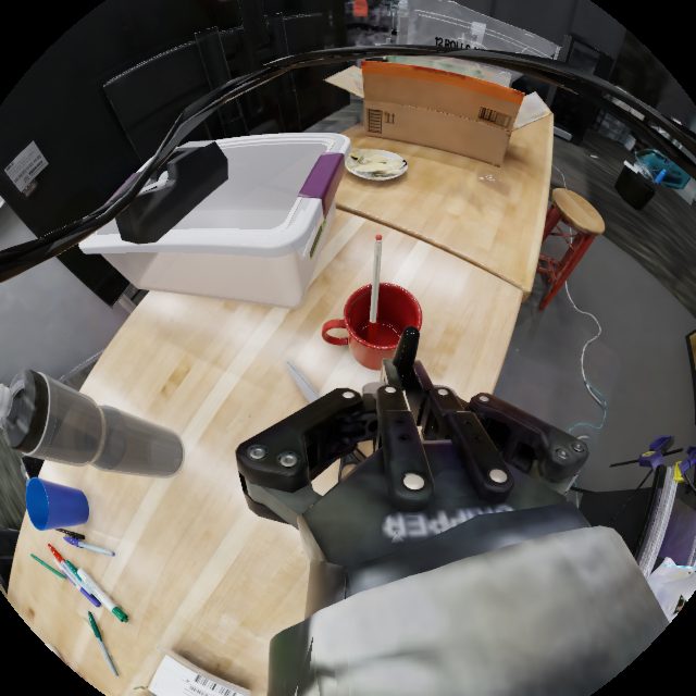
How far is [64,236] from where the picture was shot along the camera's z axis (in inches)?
3.10

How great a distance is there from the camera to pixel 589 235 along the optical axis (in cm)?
97.3

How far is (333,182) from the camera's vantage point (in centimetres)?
31.9

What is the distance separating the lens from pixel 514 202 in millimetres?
535

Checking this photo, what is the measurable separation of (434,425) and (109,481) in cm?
48.1

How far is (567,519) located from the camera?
3.5 cm

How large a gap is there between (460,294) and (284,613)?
51.6 cm

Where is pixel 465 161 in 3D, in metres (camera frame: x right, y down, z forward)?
(0.305, -0.482, 0.606)

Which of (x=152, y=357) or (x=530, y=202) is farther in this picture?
(x=530, y=202)

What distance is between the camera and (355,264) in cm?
45.7

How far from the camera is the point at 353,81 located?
22.82 inches

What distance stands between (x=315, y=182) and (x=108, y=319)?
1.358m

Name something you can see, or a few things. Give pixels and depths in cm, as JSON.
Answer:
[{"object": "grey water bottle", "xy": [129, 449], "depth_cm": 22.7}, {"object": "brown cardboard box", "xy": [394, 113], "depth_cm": 57.2}, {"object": "white plate", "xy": [349, 161], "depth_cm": 56.6}, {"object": "stool", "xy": [581, 216], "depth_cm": 97.6}]

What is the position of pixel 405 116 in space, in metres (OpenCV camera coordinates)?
(0.145, -0.588, 0.572)

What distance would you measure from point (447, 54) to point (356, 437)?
0.523 feet

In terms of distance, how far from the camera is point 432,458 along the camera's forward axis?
0.286 ft

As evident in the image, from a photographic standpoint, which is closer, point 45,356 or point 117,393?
point 117,393

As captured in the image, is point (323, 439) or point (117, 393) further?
point (117, 393)
